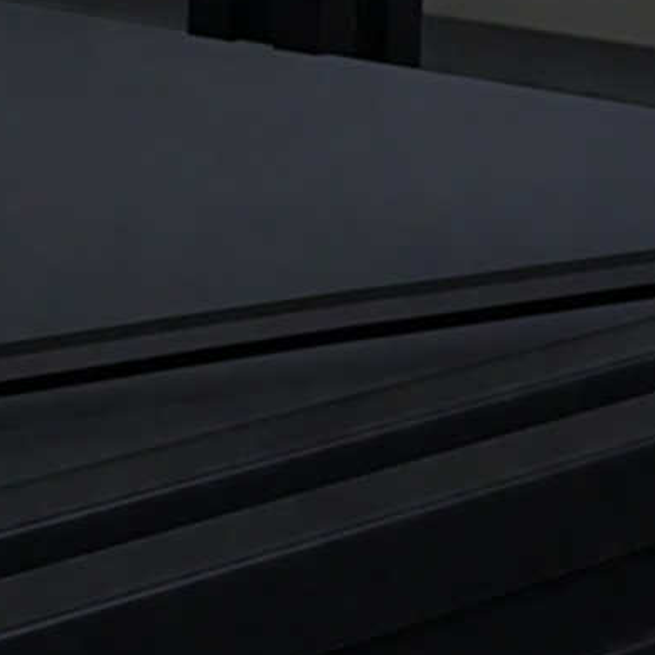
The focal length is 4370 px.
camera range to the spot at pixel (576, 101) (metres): 0.719
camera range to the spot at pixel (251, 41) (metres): 0.770
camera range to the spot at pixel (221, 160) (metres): 0.656
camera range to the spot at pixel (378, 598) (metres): 0.371
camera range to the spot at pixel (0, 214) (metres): 0.610
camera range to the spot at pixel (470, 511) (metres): 0.380
